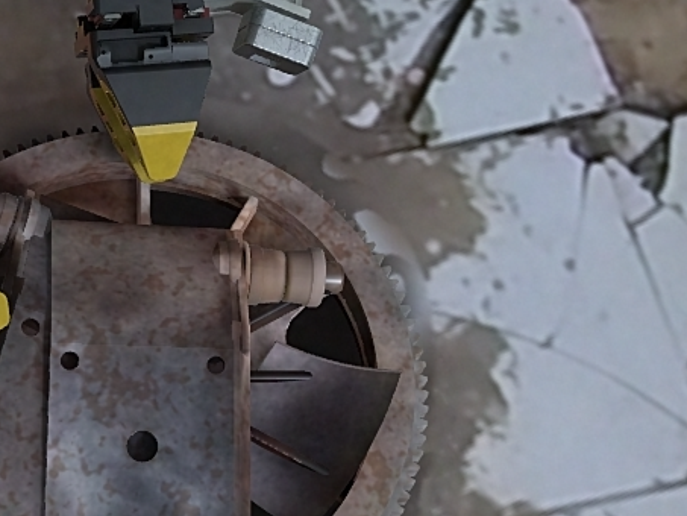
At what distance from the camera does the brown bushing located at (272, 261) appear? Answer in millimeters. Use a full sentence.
The brown bushing located at (272, 261) has a depth from the camera of 965 millimetres.

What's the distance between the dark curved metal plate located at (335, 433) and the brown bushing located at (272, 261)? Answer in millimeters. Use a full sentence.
The distance from the dark curved metal plate located at (335, 433) to the brown bushing located at (272, 261) is 103 millimetres.

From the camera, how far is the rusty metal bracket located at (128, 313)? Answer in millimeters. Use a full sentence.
The rusty metal bracket located at (128, 313) sits 921 millimetres from the camera.

